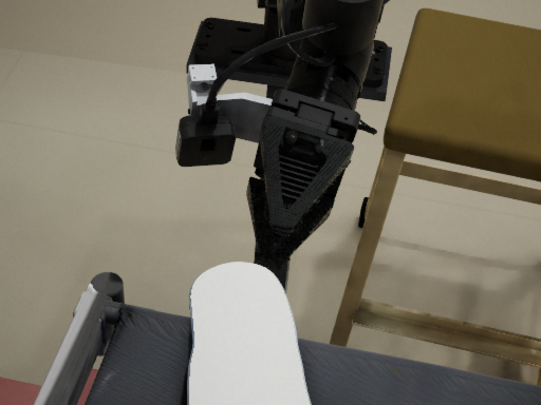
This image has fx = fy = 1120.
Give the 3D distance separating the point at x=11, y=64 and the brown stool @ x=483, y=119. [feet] Just about 3 feet.
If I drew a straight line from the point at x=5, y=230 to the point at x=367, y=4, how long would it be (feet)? About 4 feet, straight-line.
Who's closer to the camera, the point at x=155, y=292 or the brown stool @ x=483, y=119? Pretty sure it's the brown stool @ x=483, y=119.
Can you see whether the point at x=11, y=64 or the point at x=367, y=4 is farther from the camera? The point at x=11, y=64 is the farther one.
